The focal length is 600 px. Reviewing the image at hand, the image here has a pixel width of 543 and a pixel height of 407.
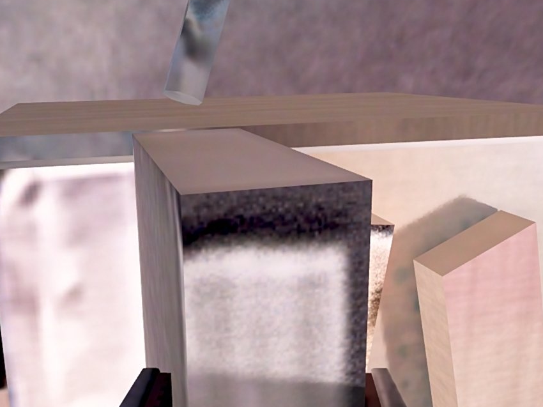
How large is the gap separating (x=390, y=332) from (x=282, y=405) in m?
0.14

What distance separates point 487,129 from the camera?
0.66 m

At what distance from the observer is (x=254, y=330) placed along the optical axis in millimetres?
118

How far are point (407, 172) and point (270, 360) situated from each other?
0.468 ft

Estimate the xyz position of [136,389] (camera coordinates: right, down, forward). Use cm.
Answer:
(-3.0, 4.1, 13.3)

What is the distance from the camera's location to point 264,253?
4.53 inches

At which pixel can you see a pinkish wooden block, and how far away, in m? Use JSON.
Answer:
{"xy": [468, 287], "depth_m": 0.238}

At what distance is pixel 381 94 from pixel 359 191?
1022 millimetres

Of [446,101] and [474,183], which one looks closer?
[474,183]

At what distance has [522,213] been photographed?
0.27 meters

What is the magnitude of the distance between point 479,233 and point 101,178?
154mm

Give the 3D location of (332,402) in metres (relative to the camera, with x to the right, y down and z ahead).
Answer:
(0.013, 0.043, 0.127)

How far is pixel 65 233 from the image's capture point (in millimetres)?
209

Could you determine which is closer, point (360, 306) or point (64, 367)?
point (360, 306)

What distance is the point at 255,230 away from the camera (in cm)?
11.4

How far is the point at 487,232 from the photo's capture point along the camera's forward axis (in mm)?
249

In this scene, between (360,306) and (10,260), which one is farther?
(10,260)

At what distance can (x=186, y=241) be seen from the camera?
110 mm
